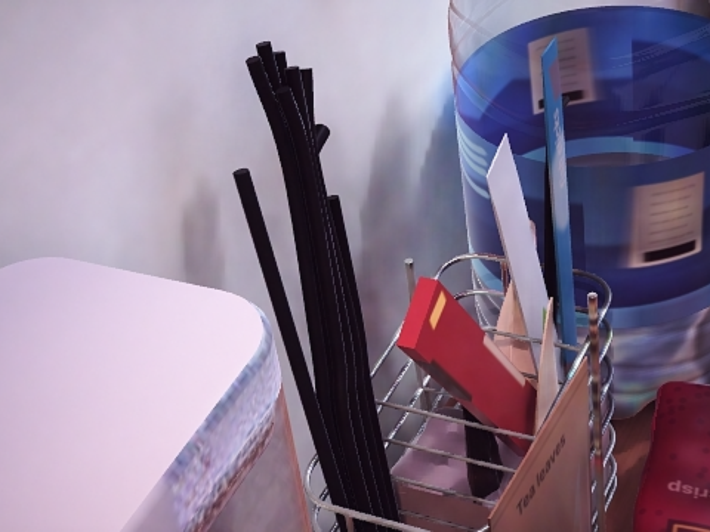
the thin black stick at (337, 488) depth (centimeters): 59.2
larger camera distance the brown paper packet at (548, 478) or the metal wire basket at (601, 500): metal wire basket
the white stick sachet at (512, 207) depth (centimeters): 59.2
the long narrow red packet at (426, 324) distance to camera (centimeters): 49.9
